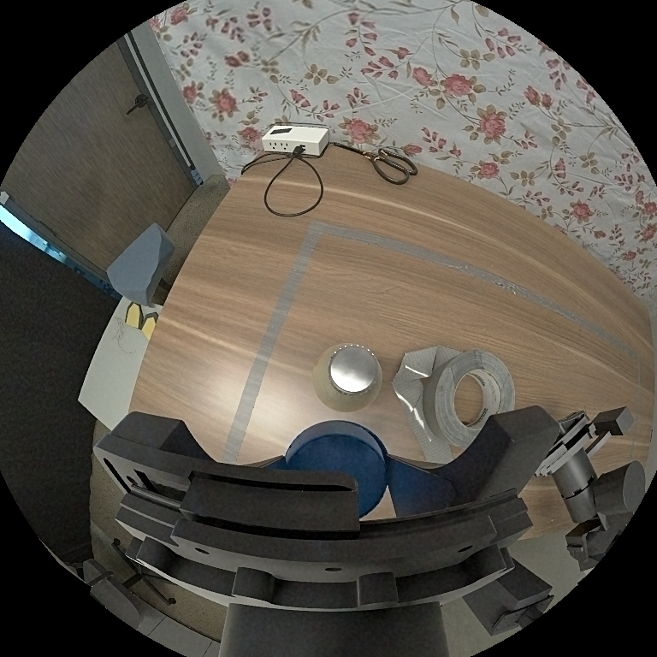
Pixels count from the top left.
Guess how far the grey duct tape @ <433, 407> is from the lens.
(A) 17 centimetres
(B) 28 centimetres
Answer: B
Determine whether the white power strip @ <304, 137> is located at a distance greater than 80 centimetres from the camera.
(A) Yes
(B) No
Answer: B
Checking: how far is the black scissors @ <399, 156> from my camera right now?
(A) 74 centimetres
(B) 28 centimetres
(C) 45 centimetres
(D) 17 centimetres
Answer: C
What's the depth of the spot at <229, 100> in this frame?
(A) 20 centimetres
(B) 39 centimetres
(C) 74 centimetres
(D) 141 centimetres
Answer: B
